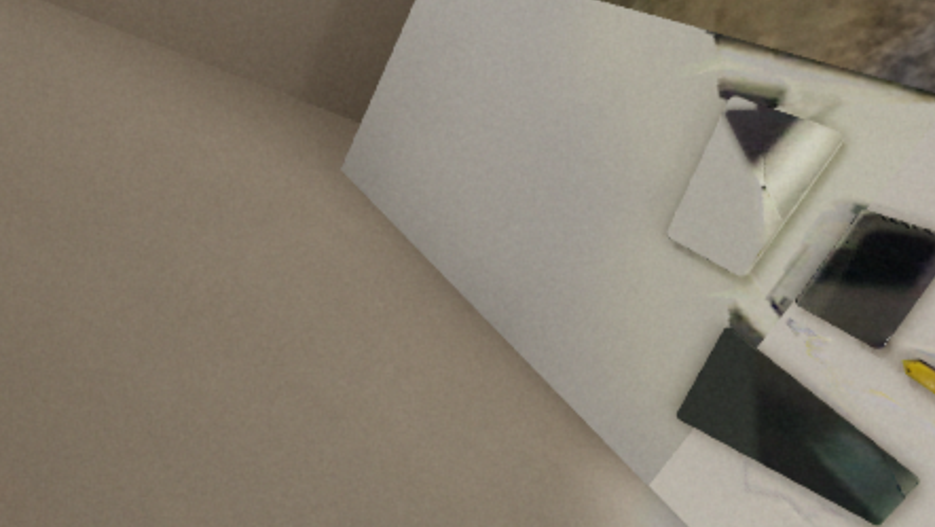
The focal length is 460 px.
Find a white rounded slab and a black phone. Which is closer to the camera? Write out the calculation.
White rounded slab: at (747, 166), depth ≈ 63.1 cm
Black phone: at (859, 280), depth ≈ 54.4 cm
Compare the depths: 54.4 < 63.1
Closer to the camera: black phone
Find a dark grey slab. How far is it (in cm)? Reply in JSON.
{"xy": [815, 449], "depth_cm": 55.0}
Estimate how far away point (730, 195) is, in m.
0.640
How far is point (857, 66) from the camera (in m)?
1.318
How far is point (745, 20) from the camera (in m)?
1.529
